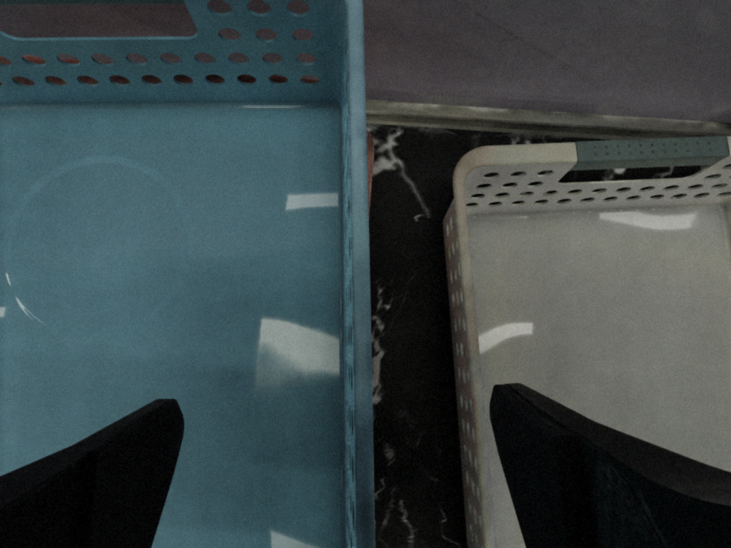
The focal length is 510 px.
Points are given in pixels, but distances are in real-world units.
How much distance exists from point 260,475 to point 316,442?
0.029 meters

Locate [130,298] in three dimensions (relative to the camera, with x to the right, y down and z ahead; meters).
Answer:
(-0.112, 0.012, 0.242)

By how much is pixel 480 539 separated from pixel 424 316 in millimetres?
130

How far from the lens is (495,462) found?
316mm

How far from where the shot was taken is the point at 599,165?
266 mm

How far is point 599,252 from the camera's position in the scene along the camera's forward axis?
13.25 inches

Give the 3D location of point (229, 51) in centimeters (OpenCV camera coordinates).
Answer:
(-5.8, -9.5, 21.6)

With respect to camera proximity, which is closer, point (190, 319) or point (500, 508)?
point (190, 319)

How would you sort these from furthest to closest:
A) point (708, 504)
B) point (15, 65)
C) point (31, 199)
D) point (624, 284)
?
point (624, 284) → point (31, 199) → point (15, 65) → point (708, 504)

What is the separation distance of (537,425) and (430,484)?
0.750 ft

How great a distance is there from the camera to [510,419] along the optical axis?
127 mm

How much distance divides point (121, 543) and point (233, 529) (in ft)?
0.435

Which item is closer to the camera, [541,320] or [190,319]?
[190,319]

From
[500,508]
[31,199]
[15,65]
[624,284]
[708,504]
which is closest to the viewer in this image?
[708,504]

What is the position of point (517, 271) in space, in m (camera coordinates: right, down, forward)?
(0.100, -0.002, 0.333)

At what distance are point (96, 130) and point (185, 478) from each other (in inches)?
6.85

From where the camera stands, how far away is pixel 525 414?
0.383ft

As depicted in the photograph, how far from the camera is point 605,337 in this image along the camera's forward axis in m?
0.329

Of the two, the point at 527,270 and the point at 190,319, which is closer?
the point at 190,319

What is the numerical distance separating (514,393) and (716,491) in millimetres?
63

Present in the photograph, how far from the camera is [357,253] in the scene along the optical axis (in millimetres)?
165

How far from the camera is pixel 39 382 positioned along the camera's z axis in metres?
0.236

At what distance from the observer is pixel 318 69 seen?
0.230m
